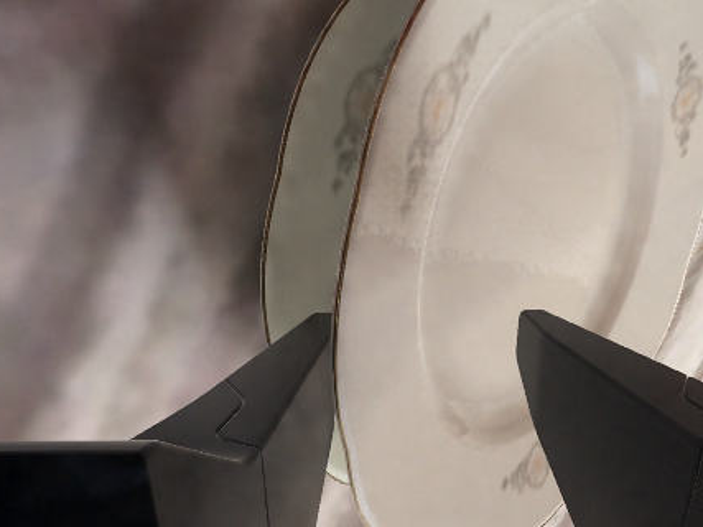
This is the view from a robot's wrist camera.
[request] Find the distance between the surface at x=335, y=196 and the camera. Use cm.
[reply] 12.7 centimeters
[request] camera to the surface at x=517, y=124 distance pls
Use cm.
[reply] 13.9 centimeters
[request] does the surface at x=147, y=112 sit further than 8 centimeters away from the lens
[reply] yes
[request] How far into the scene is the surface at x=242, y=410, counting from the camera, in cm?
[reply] 6.6 centimeters
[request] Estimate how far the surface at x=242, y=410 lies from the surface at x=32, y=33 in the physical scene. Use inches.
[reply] 3.2 inches
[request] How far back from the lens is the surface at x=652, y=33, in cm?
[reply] 16.0 centimeters
